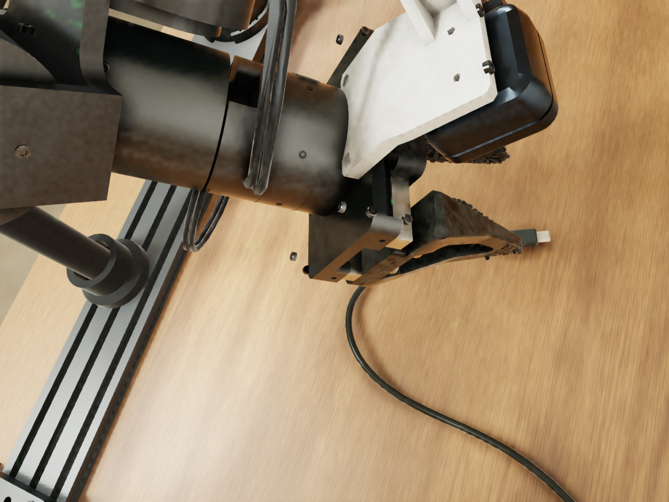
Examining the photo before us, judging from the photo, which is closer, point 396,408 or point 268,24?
point 268,24

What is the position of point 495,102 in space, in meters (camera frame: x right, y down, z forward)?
(0.050, -0.046, 0.160)

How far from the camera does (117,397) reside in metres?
0.359

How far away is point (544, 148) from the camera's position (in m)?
0.347

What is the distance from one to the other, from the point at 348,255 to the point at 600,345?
173mm

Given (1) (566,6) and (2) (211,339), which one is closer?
(2) (211,339)

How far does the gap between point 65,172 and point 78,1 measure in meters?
0.048

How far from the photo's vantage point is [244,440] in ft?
1.067

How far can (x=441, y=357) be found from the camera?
311mm

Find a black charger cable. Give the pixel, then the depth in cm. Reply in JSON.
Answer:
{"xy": [567, 498], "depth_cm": 26.1}

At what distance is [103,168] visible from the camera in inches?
6.21

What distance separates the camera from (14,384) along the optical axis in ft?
1.288

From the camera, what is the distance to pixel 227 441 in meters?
0.328

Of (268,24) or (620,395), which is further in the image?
(620,395)

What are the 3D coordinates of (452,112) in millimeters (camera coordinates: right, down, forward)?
(37, -43, 160)

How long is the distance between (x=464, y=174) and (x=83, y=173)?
0.264 metres

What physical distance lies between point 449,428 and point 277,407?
0.109 metres

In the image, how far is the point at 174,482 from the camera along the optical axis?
0.327 meters
